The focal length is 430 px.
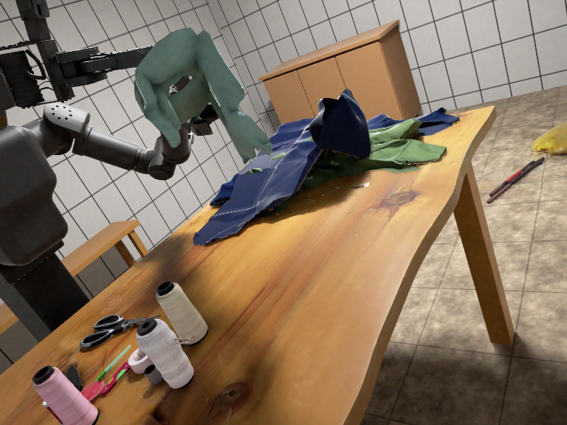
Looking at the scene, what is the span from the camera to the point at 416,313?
185.0cm

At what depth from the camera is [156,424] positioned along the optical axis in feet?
2.25

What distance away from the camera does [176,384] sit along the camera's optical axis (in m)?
0.72

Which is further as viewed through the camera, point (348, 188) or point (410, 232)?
point (348, 188)

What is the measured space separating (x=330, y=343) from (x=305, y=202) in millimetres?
569

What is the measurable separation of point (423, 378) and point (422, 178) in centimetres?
87.2

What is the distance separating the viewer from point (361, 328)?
68.7 centimetres

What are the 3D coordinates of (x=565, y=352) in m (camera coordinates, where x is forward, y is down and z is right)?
(1.428, 0.461, 0.928)

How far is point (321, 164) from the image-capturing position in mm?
1345

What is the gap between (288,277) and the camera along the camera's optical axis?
2.966 ft

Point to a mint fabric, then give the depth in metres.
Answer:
(197,94), 0.767 metres

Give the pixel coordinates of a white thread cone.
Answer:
[150,338]

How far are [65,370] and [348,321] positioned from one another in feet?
2.13

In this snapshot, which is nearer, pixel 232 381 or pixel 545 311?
pixel 232 381

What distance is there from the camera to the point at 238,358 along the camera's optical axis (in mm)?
744

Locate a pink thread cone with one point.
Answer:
(85, 414)

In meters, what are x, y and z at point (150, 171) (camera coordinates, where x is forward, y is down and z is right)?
(1.289, -0.122, -0.396)

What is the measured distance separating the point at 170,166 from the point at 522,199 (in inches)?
72.56

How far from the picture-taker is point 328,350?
67.6cm

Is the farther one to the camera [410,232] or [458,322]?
[458,322]

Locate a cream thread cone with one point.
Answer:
(189, 320)

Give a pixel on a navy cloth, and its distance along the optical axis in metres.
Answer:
[258,195], 1.303 metres
